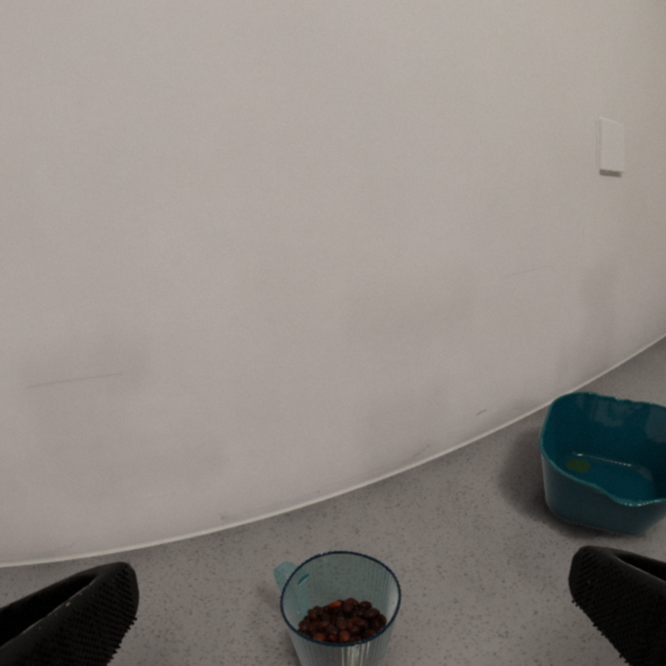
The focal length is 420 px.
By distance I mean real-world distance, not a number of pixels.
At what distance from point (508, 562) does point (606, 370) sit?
21.57 inches

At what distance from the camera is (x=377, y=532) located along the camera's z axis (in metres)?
0.446

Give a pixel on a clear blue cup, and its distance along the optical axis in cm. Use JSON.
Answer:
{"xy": [351, 664], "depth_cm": 23.4}

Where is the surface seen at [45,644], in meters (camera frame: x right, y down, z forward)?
(-0.041, 0.047, 0.040)

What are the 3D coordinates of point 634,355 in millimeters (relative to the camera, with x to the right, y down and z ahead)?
(684, 62, 797)

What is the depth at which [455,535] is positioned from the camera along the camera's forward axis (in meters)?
0.431

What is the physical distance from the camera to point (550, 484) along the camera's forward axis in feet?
1.367

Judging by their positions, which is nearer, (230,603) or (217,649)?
(217,649)

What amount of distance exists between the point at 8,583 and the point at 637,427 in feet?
2.673

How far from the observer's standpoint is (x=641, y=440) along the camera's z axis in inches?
18.59

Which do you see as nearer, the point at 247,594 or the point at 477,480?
the point at 247,594

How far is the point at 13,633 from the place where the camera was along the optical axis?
4.3cm

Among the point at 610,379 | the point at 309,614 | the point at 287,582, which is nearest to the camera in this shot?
the point at 287,582

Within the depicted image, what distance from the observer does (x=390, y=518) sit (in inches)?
18.35

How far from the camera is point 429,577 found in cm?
37.9

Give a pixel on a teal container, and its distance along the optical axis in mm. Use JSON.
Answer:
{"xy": [595, 477], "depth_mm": 477}

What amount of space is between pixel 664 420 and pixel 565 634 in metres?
0.328

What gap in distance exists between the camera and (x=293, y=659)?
0.297 m

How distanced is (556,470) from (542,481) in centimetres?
12.6
